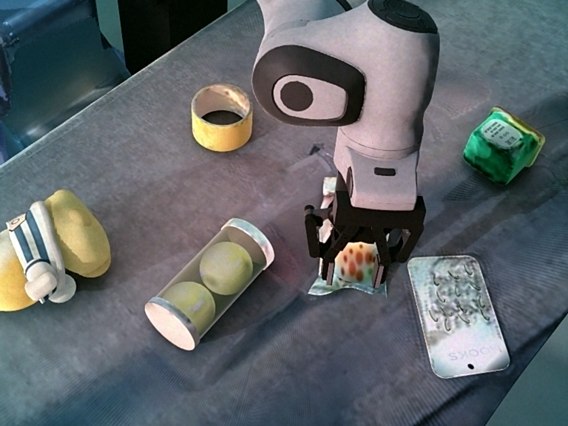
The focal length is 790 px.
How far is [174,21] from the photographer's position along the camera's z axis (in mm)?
1352

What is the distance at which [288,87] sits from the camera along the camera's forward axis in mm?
747

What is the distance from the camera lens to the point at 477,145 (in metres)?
1.10

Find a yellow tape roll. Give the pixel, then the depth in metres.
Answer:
[203,98], 1.134 metres

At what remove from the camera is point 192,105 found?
3.623 ft

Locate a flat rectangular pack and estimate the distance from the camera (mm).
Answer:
(450, 316), 984 mm

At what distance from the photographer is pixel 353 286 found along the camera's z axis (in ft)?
3.29

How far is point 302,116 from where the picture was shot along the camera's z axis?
761 millimetres

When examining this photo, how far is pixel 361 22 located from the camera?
0.73 metres

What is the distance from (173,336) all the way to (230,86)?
0.39 meters

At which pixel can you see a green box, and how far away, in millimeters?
(509, 146), 1076 millimeters

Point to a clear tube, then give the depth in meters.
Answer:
(234, 266), 0.929 meters

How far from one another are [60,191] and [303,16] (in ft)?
1.21

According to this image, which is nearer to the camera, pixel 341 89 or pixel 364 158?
pixel 341 89

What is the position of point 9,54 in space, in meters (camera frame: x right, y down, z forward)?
(-0.426, -0.247, 1.226)

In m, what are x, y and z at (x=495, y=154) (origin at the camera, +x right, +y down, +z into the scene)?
(0.291, -0.081, 1.087)

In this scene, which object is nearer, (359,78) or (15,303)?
(359,78)

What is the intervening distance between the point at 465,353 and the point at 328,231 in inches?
9.03

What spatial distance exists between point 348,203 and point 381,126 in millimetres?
82

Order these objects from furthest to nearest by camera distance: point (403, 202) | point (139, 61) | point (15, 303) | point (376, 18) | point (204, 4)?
point (139, 61)
point (204, 4)
point (15, 303)
point (403, 202)
point (376, 18)

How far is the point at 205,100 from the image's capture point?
114.1 centimetres
